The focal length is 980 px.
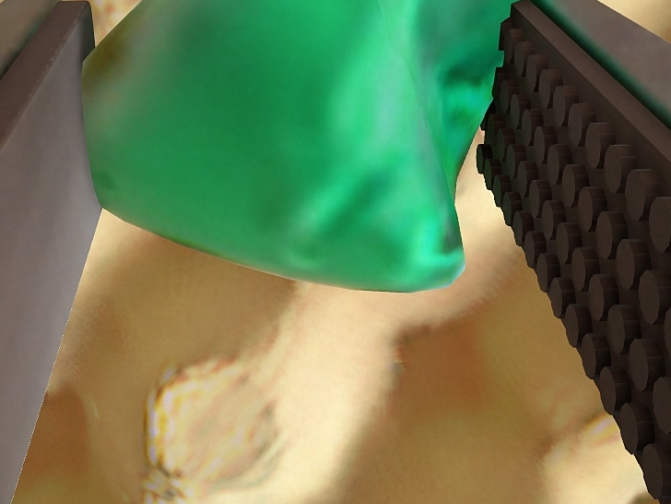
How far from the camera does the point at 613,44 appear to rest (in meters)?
0.075

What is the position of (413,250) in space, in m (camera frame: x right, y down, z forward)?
(0.007, 0.000, 0.088)

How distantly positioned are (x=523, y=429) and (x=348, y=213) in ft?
0.287

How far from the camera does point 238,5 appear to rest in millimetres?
82

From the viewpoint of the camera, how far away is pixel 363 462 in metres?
0.158

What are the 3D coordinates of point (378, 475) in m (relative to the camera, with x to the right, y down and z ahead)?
(0.007, 0.035, 0.158)

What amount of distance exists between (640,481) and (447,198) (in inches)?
3.85

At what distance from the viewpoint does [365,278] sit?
0.092 meters

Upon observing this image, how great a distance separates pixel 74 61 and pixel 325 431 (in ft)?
0.271

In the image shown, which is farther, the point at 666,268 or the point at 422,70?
the point at 422,70

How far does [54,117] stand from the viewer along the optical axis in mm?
75

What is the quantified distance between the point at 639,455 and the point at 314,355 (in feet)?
0.295

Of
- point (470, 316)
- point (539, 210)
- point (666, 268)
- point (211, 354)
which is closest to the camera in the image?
point (666, 268)

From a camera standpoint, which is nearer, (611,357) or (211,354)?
(611,357)

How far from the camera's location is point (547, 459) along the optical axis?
15.7cm

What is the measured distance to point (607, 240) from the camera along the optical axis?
0.214 feet

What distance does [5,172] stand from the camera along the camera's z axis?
0.061m

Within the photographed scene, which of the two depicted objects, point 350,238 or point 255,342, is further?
point 255,342

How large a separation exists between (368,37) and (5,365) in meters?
0.041

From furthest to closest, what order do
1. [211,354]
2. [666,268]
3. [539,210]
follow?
[211,354], [539,210], [666,268]

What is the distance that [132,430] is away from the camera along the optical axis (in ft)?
0.473

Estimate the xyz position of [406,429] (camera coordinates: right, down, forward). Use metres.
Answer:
(0.012, 0.030, 0.167)

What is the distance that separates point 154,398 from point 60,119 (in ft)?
0.229
